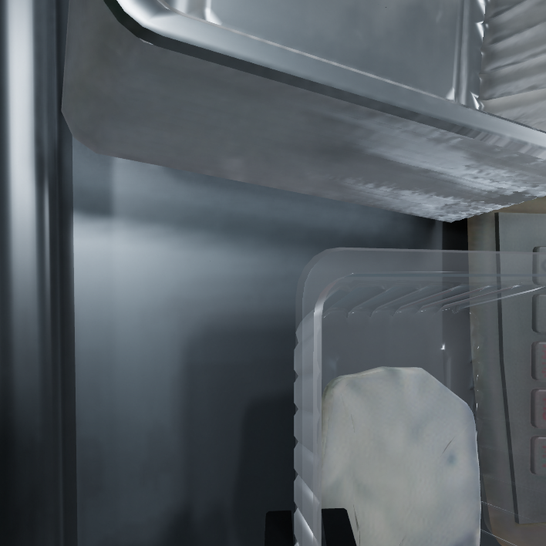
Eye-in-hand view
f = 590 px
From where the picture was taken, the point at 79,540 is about 8.5 in away.
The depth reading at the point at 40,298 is 7.6 in.
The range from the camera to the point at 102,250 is 8.7 in.
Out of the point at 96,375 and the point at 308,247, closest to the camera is the point at 96,375.
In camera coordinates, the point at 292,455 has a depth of 10.0 in.
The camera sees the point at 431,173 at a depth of 7.8 in.
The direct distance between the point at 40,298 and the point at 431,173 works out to 5.3 in.
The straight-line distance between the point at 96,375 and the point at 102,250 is 1.8 in.
